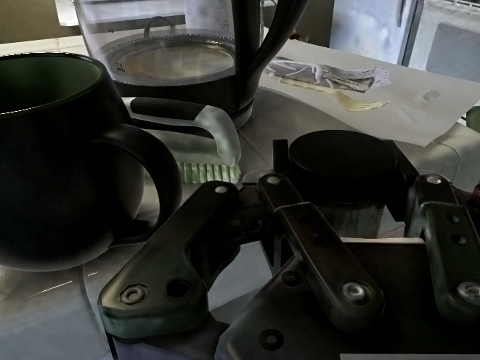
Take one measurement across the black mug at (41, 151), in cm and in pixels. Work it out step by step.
Actual size ≈ 12.9 cm
Edge pixels: (8, 55), (81, 264)
Size in the image = √((81 − 8)² + (264 − 55)²) = 221 px
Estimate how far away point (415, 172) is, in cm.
13.6
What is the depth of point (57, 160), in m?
0.160
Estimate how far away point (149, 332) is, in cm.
7.7
